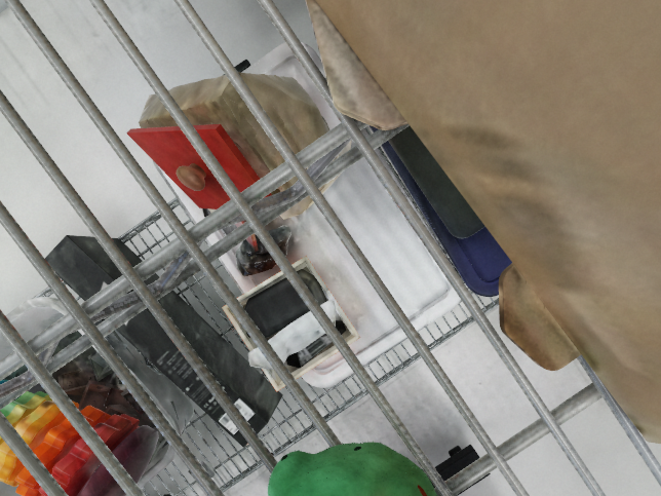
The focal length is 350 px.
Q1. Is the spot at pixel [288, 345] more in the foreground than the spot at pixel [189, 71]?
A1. Yes

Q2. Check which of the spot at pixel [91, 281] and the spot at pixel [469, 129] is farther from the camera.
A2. spot at pixel [91, 281]

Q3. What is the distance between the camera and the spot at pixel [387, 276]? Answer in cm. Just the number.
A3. 51.4

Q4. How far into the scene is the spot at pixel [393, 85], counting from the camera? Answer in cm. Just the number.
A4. 9.8

